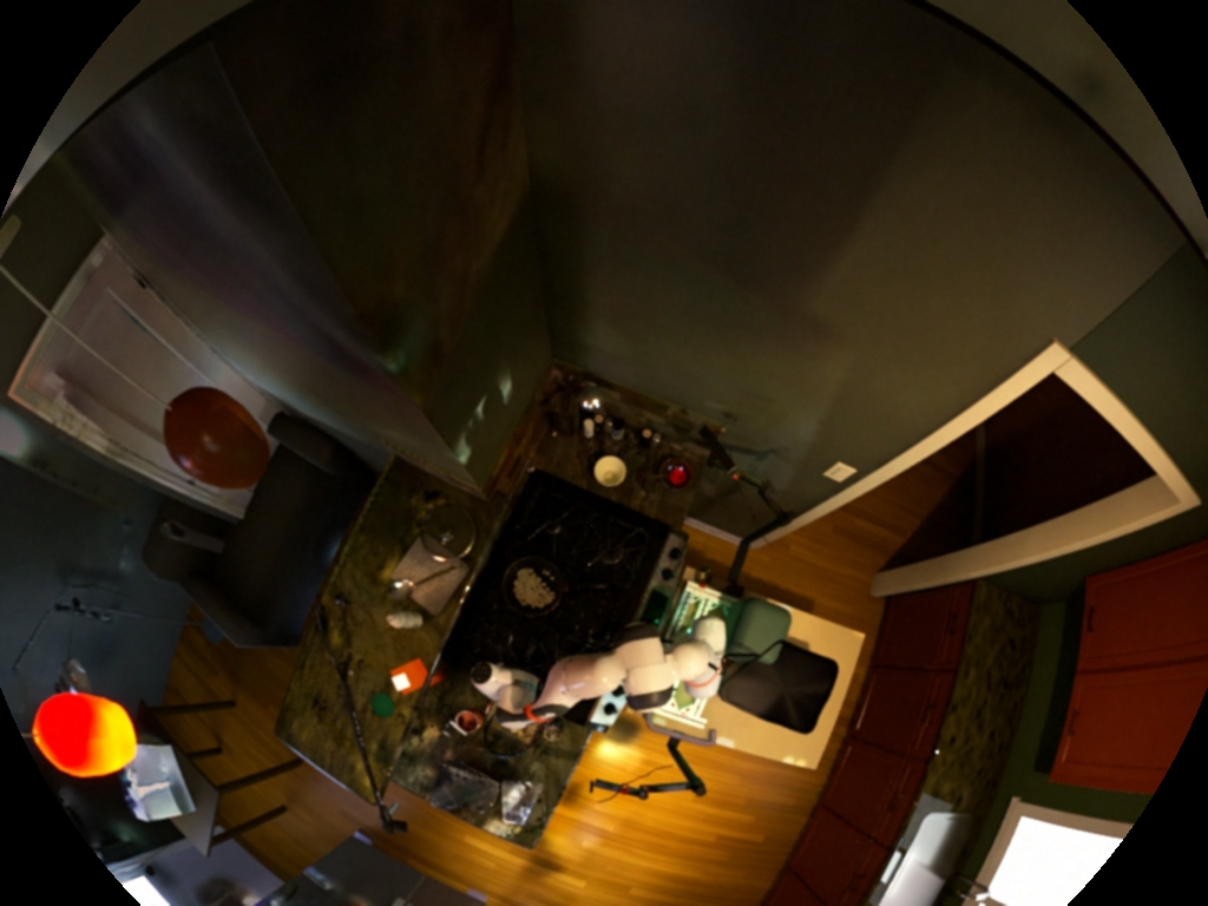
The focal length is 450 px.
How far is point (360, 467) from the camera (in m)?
2.337
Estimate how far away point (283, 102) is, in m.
0.274
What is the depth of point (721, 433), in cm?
148.8
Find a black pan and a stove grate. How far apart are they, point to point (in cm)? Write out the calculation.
Black pan: at (547, 566), depth ≈ 147.8 cm
Stove grate: at (552, 556), depth ≈ 151.2 cm
Offset in the image plane ≈ 3.3 cm
Depth offset = 151.2 - 147.8 = 3.4 cm
Total distance = sqrt(offset in the image plane^2 + depth offset^2) = sqrt(3.3^2 + 3.4^2) = 4.7 cm
